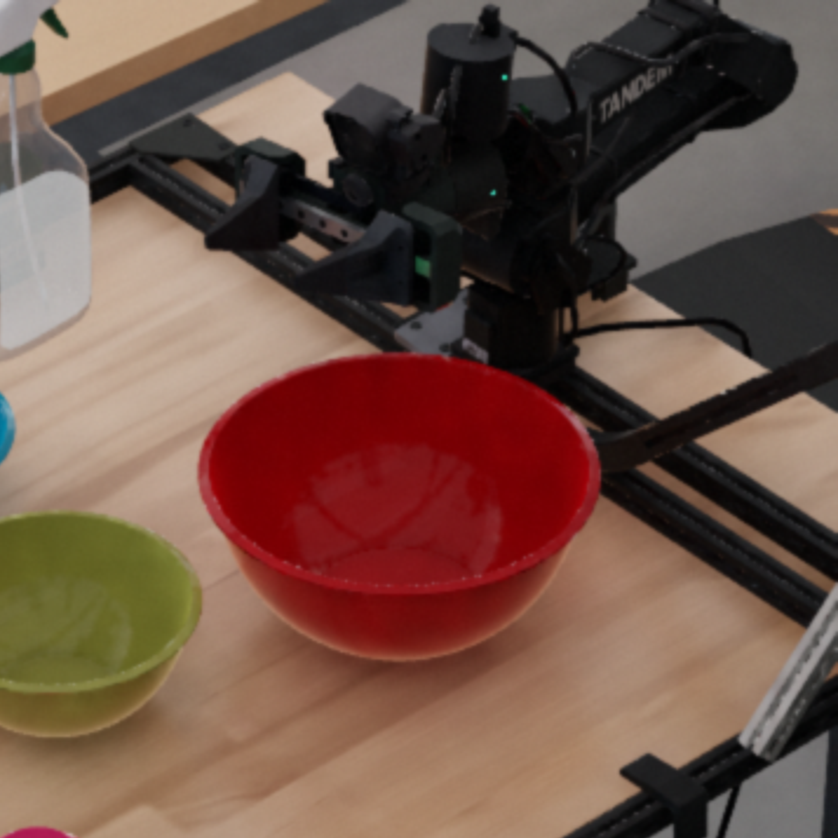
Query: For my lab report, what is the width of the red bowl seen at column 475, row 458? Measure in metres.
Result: approx. 0.25m
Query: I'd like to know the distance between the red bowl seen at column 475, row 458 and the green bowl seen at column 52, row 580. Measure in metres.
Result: approx. 0.30m
